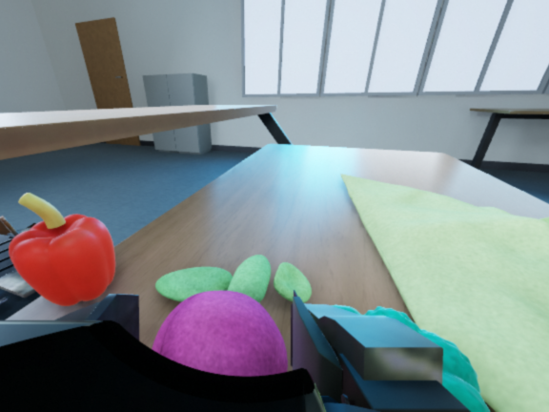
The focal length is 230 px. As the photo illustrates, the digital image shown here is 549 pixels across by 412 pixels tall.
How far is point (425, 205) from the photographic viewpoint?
251 mm

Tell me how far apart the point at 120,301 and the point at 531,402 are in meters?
0.159

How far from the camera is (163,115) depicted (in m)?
0.230

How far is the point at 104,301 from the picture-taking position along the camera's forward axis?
0.185 ft

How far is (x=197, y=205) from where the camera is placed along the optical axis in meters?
0.271

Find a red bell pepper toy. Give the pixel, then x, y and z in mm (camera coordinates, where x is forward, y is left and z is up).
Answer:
[63,266], at (105, 110, -32)

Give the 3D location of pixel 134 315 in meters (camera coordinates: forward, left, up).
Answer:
(0.069, 0.046, -0.036)

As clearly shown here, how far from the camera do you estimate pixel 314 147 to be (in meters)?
0.638

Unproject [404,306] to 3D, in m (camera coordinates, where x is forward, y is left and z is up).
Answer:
(0.154, -0.080, -0.063)

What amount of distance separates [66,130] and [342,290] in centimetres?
22.2

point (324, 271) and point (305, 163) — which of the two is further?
point (305, 163)

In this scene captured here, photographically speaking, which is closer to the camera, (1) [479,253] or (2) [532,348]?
(2) [532,348]

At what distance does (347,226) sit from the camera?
244mm

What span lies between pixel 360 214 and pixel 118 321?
243 mm

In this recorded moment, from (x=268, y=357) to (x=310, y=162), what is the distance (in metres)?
0.434

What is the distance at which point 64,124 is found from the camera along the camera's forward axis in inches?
5.51

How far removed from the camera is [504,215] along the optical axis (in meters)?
0.196
